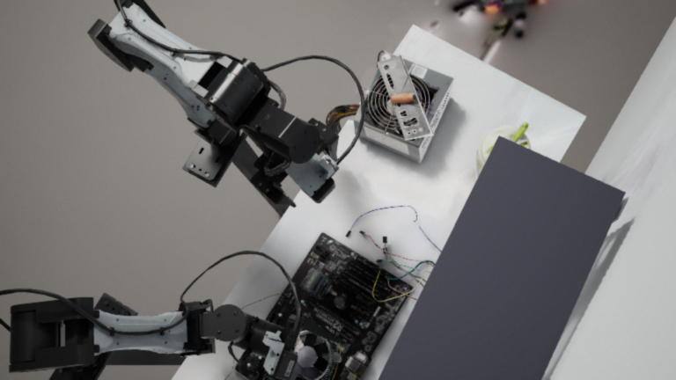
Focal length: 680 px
When the grey power supply seen at (378, 124) and the dark grey computer case seen at (508, 303) are compared by camera distance, the farther is the grey power supply.
Along the camera's viewing axis, the metal port shield plate seen at (394, 71) is 130.6 centimetres out.
The scene depth at the spot at pixel (431, 337) is 86.0 centimetres.
Looking through the camera, the spot at pixel (113, 358) is about 139.2 centimetres away.
From the lens, the spot at pixel (269, 126) is about 91.6 centimetres away.
In camera coordinates, the spot at pixel (497, 350) has a depth of 84.9 centimetres.
Relative to the camera, the spot at pixel (599, 186) sits at a depth of 88.6 centimetres.
From the lens, the spot at pixel (513, 154) is about 90.8 centimetres away.
